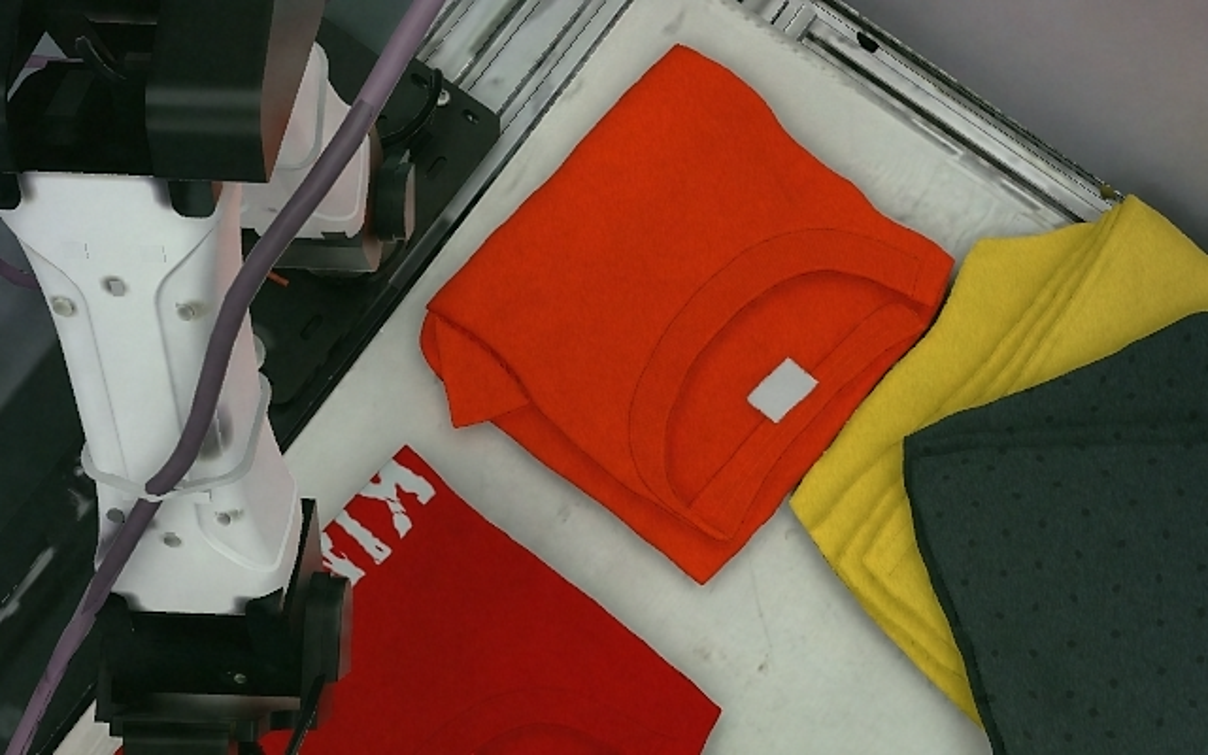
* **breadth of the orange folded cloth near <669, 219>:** 21.0 centimeters.
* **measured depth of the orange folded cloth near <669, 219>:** 79.9 centimeters.
